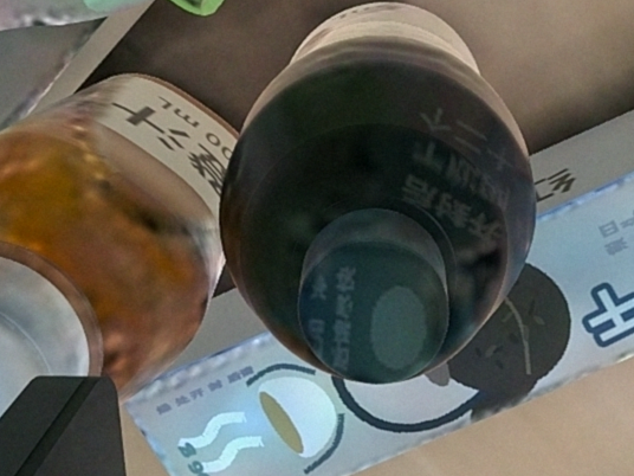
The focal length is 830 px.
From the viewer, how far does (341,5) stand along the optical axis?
0.881ft

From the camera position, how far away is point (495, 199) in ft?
0.459

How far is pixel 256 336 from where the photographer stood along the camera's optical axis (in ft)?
0.826

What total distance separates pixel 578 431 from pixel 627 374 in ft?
0.097

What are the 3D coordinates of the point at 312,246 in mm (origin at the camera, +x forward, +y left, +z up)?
(131, 1, -1)

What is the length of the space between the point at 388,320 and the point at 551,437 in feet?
0.721

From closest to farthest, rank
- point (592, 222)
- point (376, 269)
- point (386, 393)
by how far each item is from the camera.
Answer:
point (376, 269)
point (592, 222)
point (386, 393)

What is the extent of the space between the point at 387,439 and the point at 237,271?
0.123 m

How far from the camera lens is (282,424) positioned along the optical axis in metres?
0.259

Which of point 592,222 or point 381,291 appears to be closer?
point 381,291

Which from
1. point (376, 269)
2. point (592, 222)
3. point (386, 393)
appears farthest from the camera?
point (386, 393)

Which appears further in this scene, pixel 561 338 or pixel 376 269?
pixel 561 338

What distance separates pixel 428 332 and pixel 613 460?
0.756 feet

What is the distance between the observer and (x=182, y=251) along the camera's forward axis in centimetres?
19.6

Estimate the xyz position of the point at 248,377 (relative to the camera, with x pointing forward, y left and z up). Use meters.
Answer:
(0.255, 0.020, -0.041)

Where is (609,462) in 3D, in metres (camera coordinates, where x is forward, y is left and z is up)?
(0.319, -0.114, -0.087)

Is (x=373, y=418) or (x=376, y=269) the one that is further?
(x=373, y=418)

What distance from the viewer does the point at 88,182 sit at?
0.618 ft

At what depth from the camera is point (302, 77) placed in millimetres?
157

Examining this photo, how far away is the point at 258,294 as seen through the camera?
0.146m

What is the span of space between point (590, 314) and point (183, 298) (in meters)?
0.119

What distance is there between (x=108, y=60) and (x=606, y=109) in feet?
0.553

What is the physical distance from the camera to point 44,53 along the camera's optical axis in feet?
0.792
